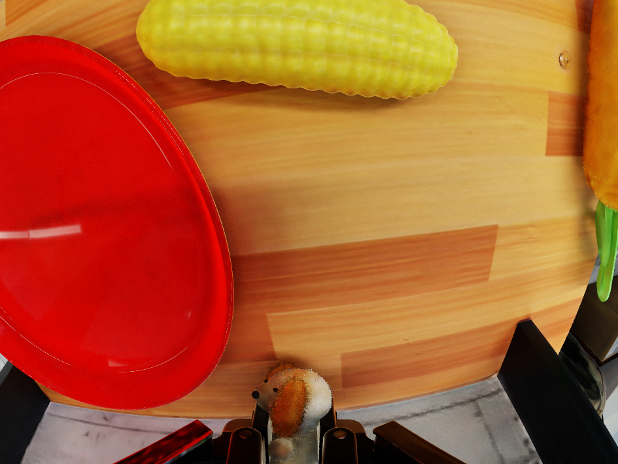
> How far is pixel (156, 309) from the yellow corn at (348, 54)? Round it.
12 centimetres
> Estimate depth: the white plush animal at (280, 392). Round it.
11 centimetres
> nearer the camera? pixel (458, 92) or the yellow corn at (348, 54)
The yellow corn at (348, 54)
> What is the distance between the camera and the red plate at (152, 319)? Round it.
13 centimetres
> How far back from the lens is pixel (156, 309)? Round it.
13 centimetres
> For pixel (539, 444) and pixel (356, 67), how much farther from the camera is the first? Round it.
4 centimetres
